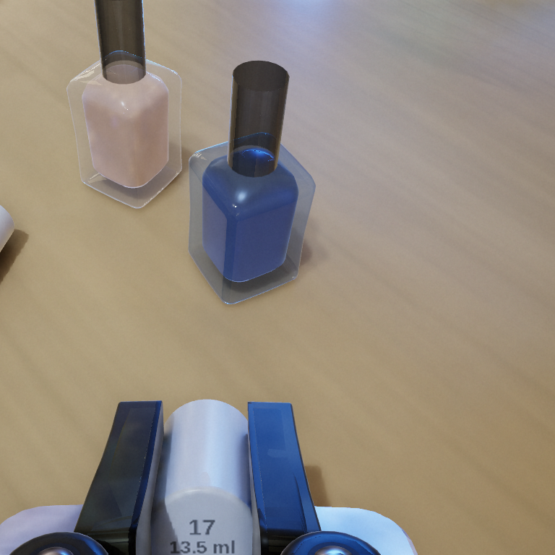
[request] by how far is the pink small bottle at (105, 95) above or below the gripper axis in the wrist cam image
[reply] 0.061 meters up
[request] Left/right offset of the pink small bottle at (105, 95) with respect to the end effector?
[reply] 0.030 meters to the left
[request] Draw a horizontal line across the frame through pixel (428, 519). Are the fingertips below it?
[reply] no
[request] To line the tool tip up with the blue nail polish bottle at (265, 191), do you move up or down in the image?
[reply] up
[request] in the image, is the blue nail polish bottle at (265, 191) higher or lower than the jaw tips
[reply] higher
